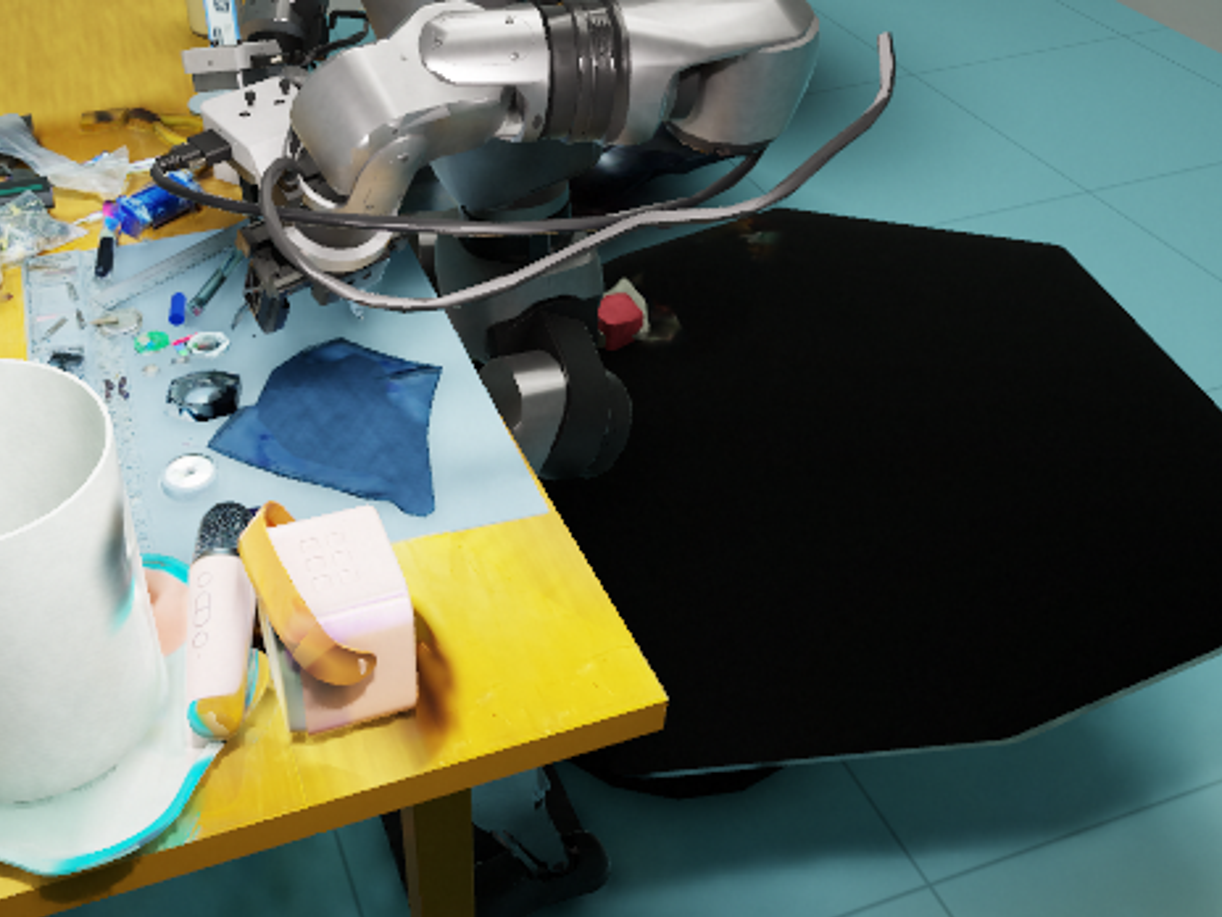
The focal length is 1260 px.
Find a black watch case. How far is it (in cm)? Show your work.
Location: (209, 401)
Endpoints: (166, 395), (239, 395)
Span in the image = 239 - 166 = 73 px
True span ≈ 4.7 cm
Depth = focal length * true span / span in the image = 1260 * 4.7 / 73 = 81.1 cm
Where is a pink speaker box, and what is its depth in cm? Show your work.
Location: (338, 641)
Endpoints: (310, 519), (363, 721)
Span in the image = sqrt((363 - 310)^2 + (721 - 519)^2) = 209 px
True span ≈ 10.2 cm
Depth = focal length * true span / span in the image = 1260 * 10.2 / 209 = 61.5 cm
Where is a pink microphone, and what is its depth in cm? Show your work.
Location: (227, 583)
Endpoints: (187, 620), (252, 620)
Span in the image = 252 - 187 = 65 px
True span ≈ 3.1 cm
Depth = focal length * true span / span in the image = 1260 * 3.1 / 65 = 60.1 cm
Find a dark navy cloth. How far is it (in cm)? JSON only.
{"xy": [330, 401], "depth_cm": 81.7}
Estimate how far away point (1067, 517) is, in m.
1.162
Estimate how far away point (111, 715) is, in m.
0.581
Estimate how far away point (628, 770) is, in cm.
97.2
